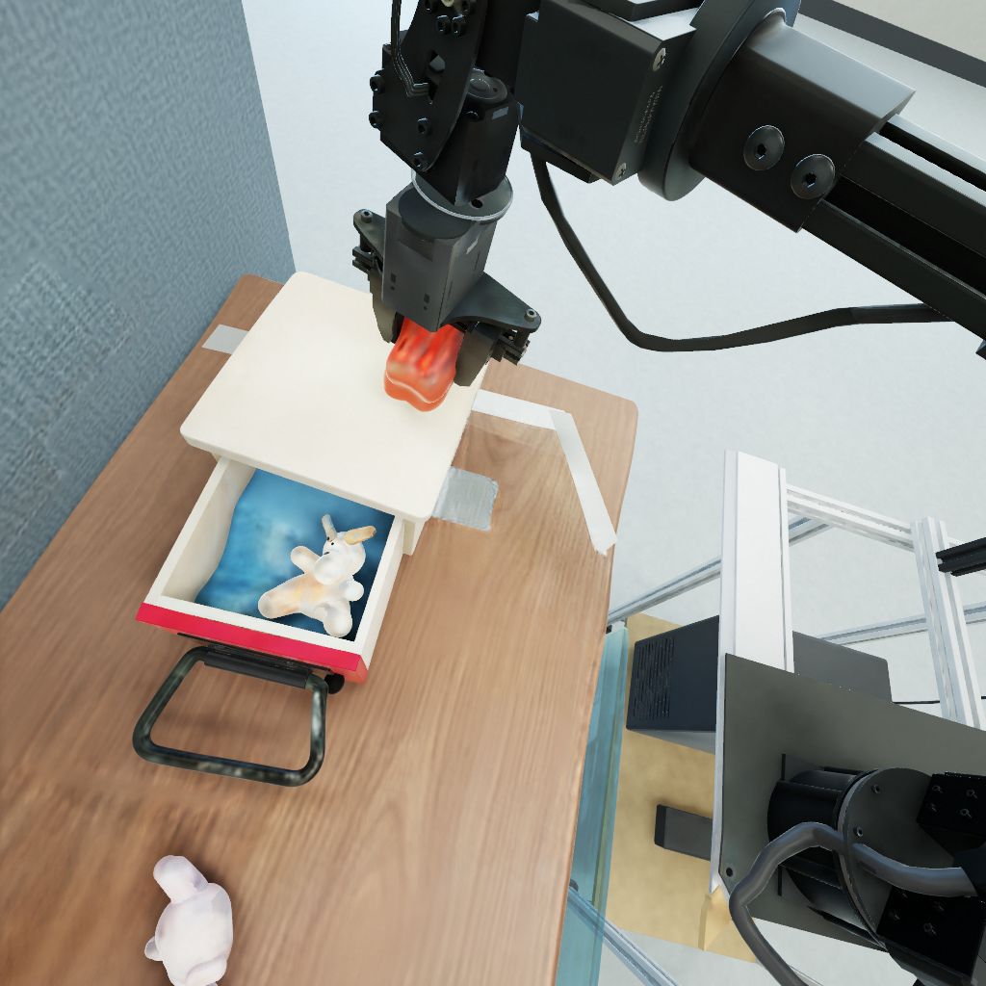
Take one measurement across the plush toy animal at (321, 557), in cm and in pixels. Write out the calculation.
True size: about 5.8 cm
Edge pixels: (305, 615), (332, 521)
Apparent size = sqrt((332 - 305)^2 + (615 - 521)^2) = 98 px
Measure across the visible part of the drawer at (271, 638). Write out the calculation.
True size: about 12.2 cm
Edge pixels: (147, 595), (367, 671)
Apparent size = sqrt((367 - 147)^2 + (671 - 595)^2) = 233 px
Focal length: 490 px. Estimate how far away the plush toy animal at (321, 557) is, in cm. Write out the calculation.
Depth = focal length * true size / apparent size = 490 * 5.8 / 98 = 29.0 cm
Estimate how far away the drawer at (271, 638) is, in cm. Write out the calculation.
Depth = focal length * true size / apparent size = 490 * 12.2 / 233 = 25.7 cm
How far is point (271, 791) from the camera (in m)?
0.30
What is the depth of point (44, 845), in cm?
27.0
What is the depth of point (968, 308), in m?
0.11
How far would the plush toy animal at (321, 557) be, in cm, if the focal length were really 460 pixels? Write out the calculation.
Depth = focal length * true size / apparent size = 460 * 5.8 / 98 = 27.2 cm
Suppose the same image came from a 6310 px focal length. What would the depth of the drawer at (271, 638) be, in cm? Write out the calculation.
Depth = focal length * true size / apparent size = 6310 * 12.2 / 233 = 330.4 cm
